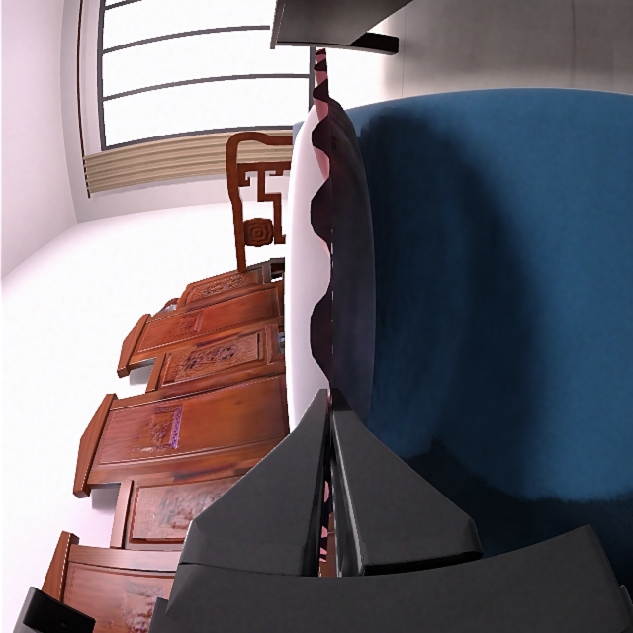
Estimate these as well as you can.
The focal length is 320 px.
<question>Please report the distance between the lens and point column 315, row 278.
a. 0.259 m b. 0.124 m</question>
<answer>b</answer>
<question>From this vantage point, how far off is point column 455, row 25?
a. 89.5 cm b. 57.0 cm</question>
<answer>b</answer>
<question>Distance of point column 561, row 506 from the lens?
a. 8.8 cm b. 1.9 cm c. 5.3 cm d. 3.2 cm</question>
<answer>a</answer>
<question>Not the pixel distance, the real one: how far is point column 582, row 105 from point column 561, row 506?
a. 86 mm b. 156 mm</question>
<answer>b</answer>
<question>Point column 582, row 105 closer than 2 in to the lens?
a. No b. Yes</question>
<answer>a</answer>
